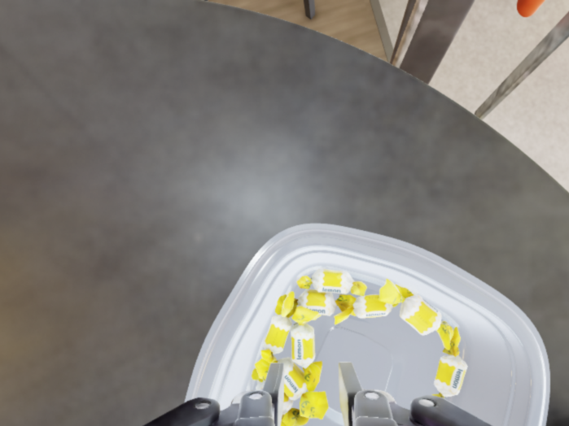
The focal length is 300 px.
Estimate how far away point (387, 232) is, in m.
0.211
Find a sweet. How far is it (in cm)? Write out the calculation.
Pixel: (304, 354)
Edge pixels: (305, 307), (307, 389)
Size in pixels = √((307 - 305)² + (389 - 307)²) = 82 px
Real size ≈ 5.3 cm
Depth = focal length · real size / size in pixels = 300 · 5.3 / 82 = 19.4 cm
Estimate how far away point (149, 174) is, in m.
0.226
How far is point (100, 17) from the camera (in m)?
0.236
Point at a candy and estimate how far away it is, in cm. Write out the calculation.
Pixel: (321, 275)
Edge pixels: (299, 278), (364, 284)
Size in pixels = √((364 - 299)² + (284 - 278)²) = 65 px
Real size ≈ 4.3 cm
Depth = focal length · real size / size in pixels = 300 · 4.3 / 65 = 19.8 cm
